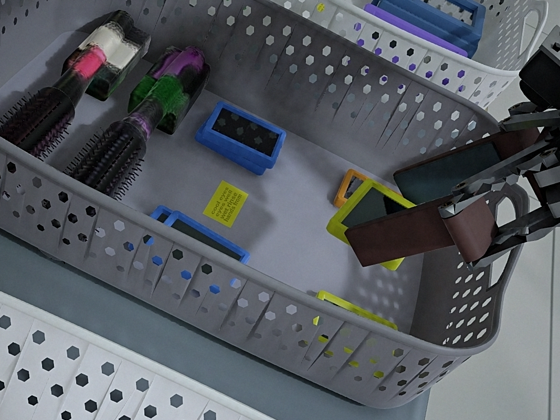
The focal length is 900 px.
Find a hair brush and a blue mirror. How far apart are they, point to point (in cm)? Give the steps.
Hair brush: at (104, 70), depth ≈ 59.4 cm
Blue mirror: at (246, 137), depth ≈ 60.5 cm
Gap in the image plane ≈ 10.3 cm
Depth gap = 60.5 - 59.4 = 1.1 cm
Total distance = √(gap in the image plane² + depth gap²) = √(10.3² + 1.1²) = 10.4 cm
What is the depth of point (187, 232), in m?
0.518
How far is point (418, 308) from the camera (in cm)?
56.3
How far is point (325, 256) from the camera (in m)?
0.568
